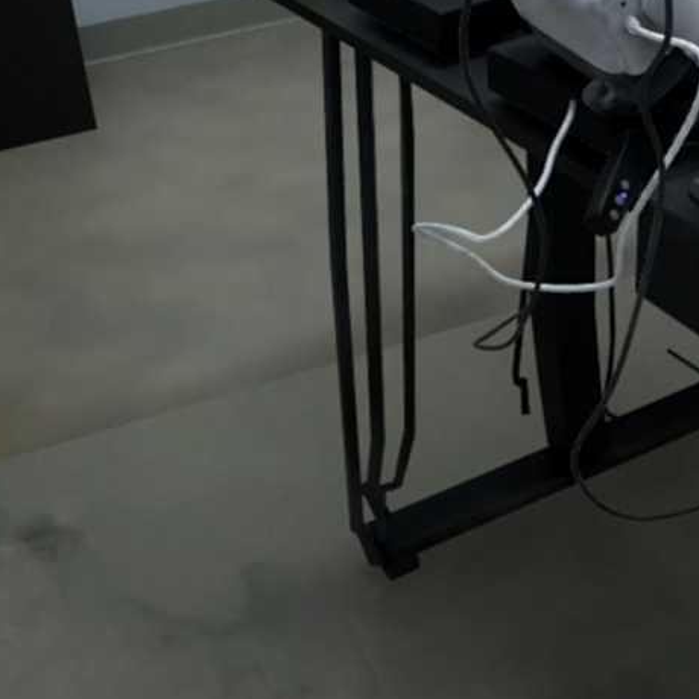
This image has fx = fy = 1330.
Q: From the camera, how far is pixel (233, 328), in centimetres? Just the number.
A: 223
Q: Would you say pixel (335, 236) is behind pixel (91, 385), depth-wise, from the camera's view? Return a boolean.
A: false
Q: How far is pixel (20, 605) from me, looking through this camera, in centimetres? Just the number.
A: 174
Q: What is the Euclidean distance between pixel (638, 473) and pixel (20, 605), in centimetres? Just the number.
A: 85
